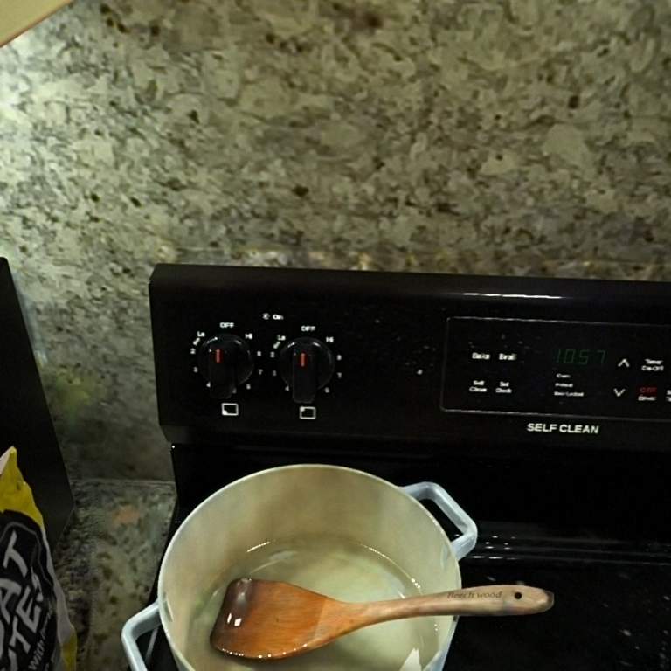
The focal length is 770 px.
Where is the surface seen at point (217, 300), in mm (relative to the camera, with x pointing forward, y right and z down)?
(674, -104, -31)

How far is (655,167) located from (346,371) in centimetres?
32.7

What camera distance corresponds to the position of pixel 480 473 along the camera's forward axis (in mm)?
766

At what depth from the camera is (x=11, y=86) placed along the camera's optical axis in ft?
2.193

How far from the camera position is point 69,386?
33.94 inches

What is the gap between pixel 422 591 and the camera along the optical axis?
0.714 metres

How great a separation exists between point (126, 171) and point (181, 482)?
1.046ft

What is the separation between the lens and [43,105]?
67.7 centimetres

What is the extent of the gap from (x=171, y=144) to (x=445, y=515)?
18.07 inches

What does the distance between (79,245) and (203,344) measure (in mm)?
181

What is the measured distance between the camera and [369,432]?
2.337 feet

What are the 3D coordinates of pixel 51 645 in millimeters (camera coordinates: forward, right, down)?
(619, -229, 250)

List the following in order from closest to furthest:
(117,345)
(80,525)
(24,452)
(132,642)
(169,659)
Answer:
1. (132,642)
2. (169,659)
3. (24,452)
4. (117,345)
5. (80,525)

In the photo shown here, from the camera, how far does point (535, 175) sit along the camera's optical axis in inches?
27.05

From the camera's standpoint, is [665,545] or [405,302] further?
[665,545]

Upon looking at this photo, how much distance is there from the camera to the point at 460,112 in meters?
0.658

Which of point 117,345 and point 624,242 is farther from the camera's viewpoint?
point 117,345
